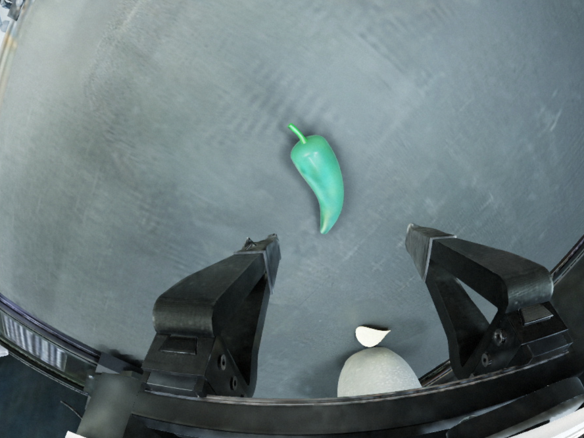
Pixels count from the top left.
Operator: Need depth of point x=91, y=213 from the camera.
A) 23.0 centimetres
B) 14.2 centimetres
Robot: A)
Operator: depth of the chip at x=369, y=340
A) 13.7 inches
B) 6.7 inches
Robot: A)
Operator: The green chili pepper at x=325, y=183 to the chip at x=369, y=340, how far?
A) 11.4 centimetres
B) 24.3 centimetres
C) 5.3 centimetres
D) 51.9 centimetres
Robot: B)
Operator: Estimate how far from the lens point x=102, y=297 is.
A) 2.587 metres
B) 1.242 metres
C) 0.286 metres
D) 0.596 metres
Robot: C)
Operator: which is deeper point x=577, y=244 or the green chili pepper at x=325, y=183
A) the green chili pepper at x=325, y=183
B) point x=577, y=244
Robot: B)
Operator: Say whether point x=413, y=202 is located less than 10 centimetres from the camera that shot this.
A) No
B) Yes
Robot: A)
